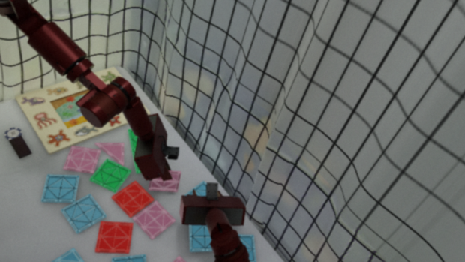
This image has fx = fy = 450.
Operator: Can I get the width of the red square tile near (140, 199)? Measure in inches.
Robot: 2.9 inches
Operator: Distance of the pink square tile near (172, 182) from the lens? Measure in inches.
Robot: 45.7 inches
Operator: What's the range from the camera to the wooden animal puzzle board near (59, 106)? Measure in inches.
Robot: 50.6 inches
Operator: Please compute the straight-line distance between the wooden animal puzzle board near (59, 106) and the red square tile near (140, 199). Measure in inches.
Robot: 14.8 inches
